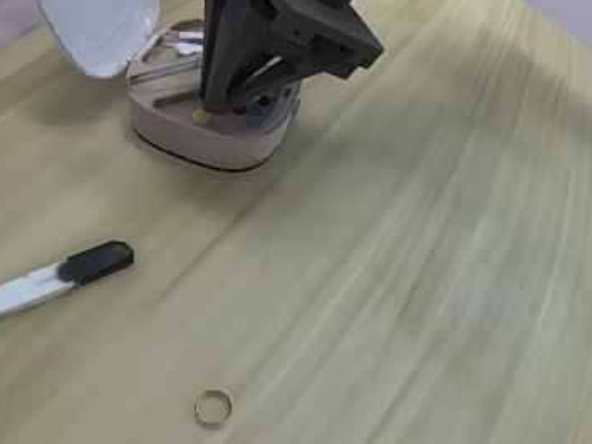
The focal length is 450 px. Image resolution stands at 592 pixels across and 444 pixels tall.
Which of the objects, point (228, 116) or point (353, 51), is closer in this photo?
point (353, 51)

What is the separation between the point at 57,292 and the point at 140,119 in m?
0.124

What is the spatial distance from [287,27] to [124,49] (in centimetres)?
17.9

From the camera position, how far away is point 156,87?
0.283 m

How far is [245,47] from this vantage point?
0.674ft

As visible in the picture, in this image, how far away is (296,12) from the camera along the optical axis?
0.550 feet

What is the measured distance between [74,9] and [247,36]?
0.466 feet

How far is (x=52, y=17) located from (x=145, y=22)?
0.306ft

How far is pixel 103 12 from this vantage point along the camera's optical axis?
271 millimetres

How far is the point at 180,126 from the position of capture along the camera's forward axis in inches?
10.39

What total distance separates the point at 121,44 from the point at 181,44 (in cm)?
4.6

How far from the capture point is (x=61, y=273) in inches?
8.76

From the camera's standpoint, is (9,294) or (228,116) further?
(228,116)

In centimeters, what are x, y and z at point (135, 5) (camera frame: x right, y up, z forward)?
(-12.0, 16.9, 30.1)

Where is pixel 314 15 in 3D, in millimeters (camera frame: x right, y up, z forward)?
(11, 86, 176)

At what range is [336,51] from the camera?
21.0 centimetres

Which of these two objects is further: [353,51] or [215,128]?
[215,128]

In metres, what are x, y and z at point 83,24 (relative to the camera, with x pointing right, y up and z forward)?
(-0.140, 0.134, 0.255)

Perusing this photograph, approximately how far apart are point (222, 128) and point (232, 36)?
89 mm

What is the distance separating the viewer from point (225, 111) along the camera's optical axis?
26.6 cm

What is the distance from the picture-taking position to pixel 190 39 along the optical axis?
0.308 metres
